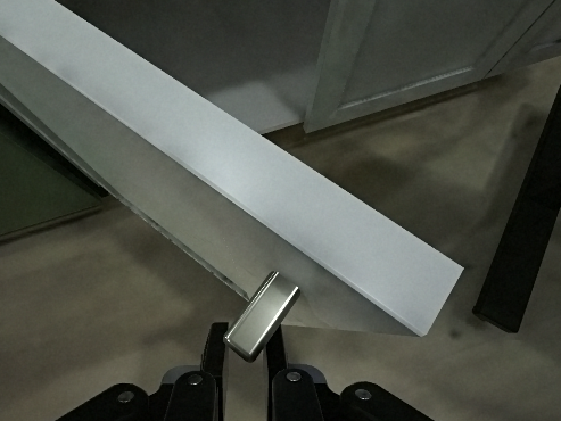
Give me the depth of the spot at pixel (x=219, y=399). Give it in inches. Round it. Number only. 4
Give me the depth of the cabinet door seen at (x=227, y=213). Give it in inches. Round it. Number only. 4
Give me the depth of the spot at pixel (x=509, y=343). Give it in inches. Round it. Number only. 29
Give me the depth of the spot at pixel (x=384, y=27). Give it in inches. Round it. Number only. 21
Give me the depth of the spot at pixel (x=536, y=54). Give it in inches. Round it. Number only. 31
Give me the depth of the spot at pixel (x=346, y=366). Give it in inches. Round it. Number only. 28
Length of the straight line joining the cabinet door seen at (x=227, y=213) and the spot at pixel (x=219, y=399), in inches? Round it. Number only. 2
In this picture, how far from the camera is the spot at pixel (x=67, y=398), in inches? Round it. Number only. 26
